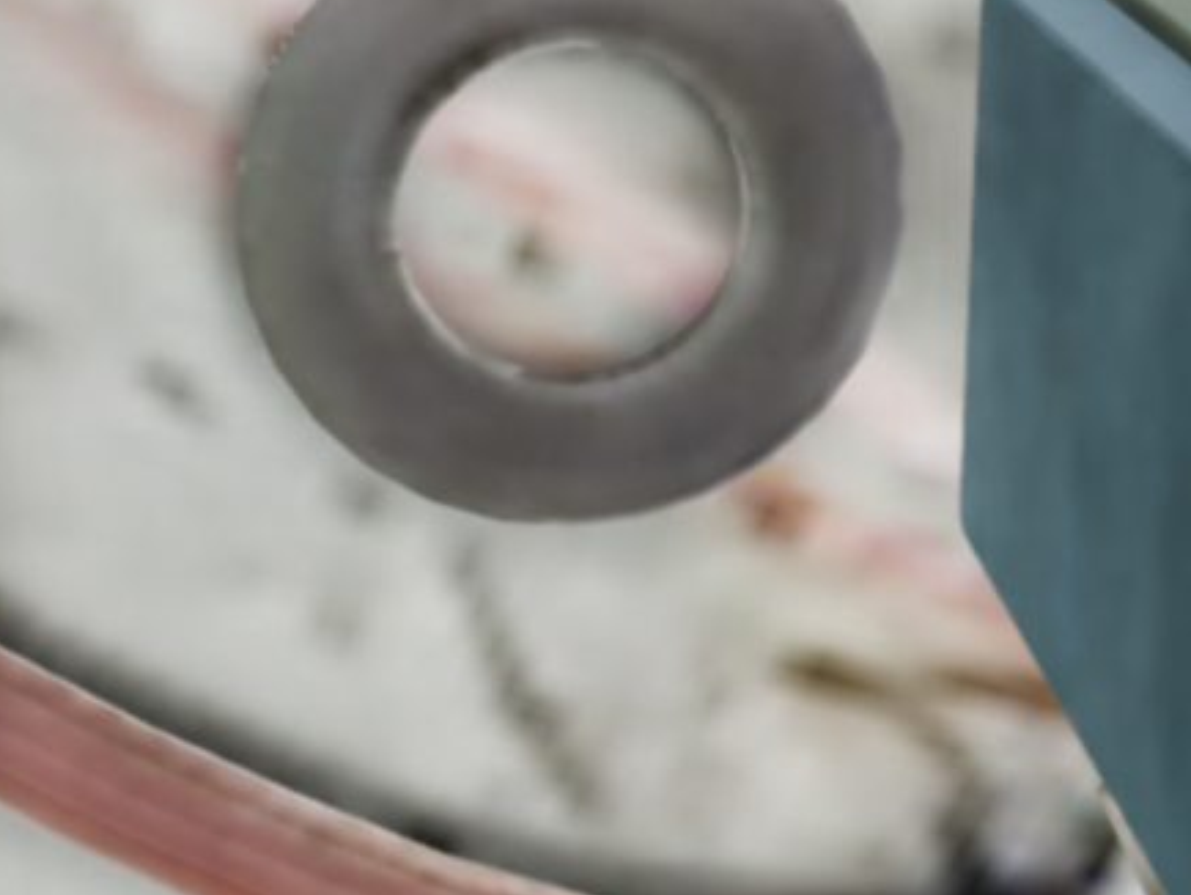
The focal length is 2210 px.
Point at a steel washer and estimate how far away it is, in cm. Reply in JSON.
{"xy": [805, 297], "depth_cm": 9.8}
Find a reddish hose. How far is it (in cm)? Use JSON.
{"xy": [39, 764], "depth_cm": 10.1}
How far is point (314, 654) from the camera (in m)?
0.107
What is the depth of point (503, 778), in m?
0.111
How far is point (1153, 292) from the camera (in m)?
0.064
